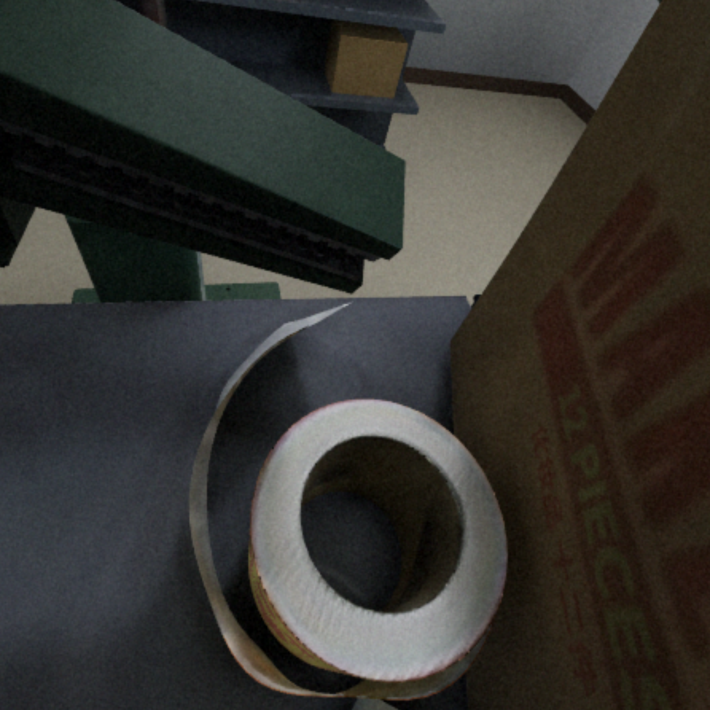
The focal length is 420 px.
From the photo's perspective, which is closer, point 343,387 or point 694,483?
point 694,483

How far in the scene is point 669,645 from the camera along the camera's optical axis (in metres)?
0.075

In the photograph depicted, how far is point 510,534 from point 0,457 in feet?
0.567

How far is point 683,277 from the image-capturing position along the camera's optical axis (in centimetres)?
8.3

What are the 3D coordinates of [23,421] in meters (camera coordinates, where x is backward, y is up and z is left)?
(-0.150, -0.025, 0.127)

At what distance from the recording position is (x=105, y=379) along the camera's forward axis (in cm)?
16.6

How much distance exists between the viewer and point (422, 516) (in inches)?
5.38

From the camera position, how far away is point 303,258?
3.40 inches

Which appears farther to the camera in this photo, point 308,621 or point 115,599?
point 115,599

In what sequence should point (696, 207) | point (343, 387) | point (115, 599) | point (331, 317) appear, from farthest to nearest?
1. point (331, 317)
2. point (343, 387)
3. point (115, 599)
4. point (696, 207)

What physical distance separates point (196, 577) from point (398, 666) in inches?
2.99

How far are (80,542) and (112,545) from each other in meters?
0.010

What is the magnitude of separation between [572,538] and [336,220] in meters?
0.089

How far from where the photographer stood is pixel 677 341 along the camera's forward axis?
3.24 inches

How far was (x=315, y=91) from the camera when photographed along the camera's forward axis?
166.4 cm

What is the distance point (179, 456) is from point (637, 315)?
15.0 cm

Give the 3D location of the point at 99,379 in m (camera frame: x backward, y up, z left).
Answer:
(-0.165, -0.010, 0.107)

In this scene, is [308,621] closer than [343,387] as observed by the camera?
Yes

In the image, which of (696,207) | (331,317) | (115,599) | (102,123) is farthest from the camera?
(331,317)

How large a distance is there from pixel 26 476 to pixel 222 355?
0.083 m

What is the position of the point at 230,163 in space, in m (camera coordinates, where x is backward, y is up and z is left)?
(-0.064, 0.031, 0.021)

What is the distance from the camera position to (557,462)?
11.2cm

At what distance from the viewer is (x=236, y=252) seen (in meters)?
0.084
